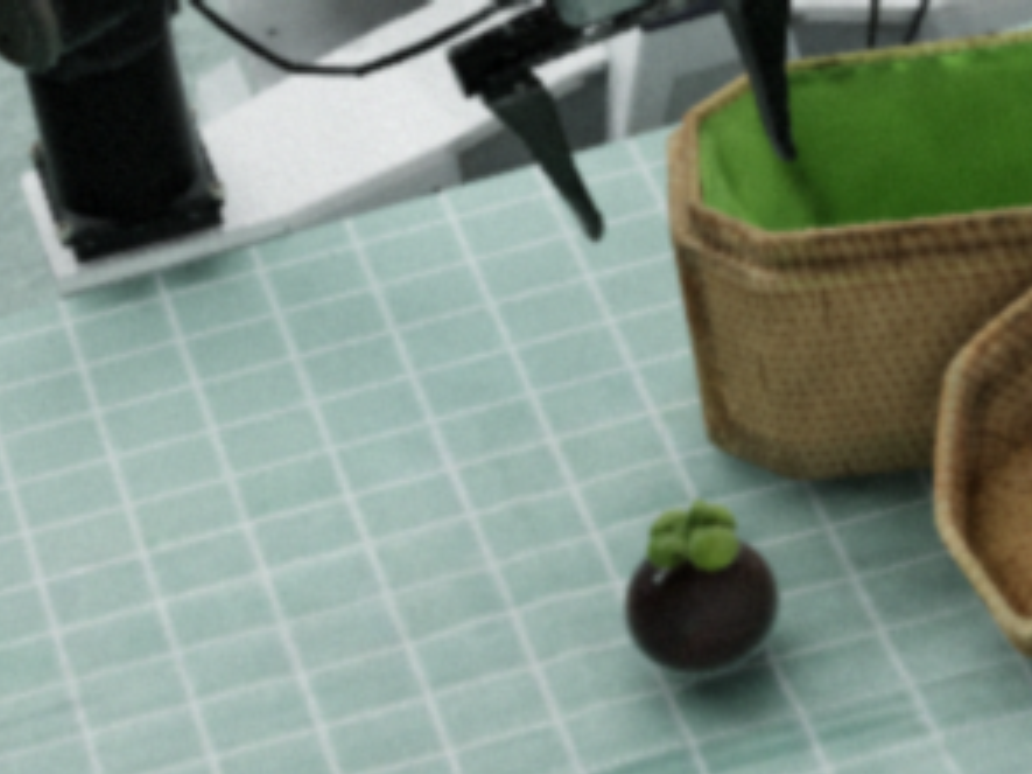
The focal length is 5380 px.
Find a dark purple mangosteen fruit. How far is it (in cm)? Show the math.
Location: (690, 614)
Edges: (648, 532), (743, 661)
Size in pixels = sqrt((743 - 648)**2 + (661 - 532)**2) = 160 px
Physical size ~ 6.7 cm
Depth = focal length * physical size / size in pixels = 5380 * 6.7 / 160 = 225.3 cm
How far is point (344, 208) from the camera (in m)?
2.603
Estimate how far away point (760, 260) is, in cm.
225.8
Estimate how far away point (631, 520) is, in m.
2.319
